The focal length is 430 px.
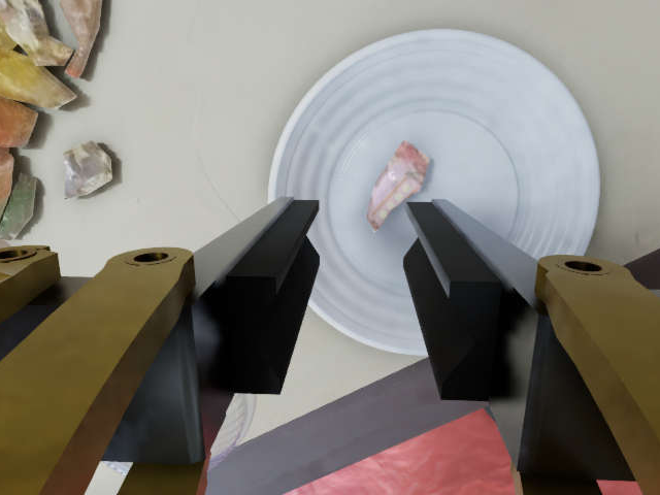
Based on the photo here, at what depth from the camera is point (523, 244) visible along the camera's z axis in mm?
180

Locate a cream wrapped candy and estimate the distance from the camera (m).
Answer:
[33, 24], 0.164 m

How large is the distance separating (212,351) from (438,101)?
143 mm

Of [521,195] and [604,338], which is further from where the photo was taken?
[521,195]

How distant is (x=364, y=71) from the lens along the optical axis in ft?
0.522

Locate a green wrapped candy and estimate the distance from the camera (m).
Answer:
[21, 206], 0.186 m

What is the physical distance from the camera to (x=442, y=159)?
0.571 feet

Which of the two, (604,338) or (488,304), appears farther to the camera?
(488,304)

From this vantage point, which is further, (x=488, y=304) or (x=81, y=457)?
(x=488, y=304)

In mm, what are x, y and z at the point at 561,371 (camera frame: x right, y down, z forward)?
(27, 15, 50)

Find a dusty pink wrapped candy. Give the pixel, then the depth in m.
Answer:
(88, 19), 0.164 m

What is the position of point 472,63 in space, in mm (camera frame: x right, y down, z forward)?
(52, -67, 157)

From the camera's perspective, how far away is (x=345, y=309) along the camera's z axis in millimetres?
186

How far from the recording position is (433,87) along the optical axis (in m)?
0.165

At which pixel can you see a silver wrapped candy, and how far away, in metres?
(81, 180), 0.181 metres

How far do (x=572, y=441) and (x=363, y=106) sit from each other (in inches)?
5.53

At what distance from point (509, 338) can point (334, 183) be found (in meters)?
0.130

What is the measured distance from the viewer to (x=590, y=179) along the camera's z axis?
162mm

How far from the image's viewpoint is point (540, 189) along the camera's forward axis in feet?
0.567

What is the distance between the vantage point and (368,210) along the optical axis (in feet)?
0.577

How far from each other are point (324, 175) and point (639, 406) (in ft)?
0.520
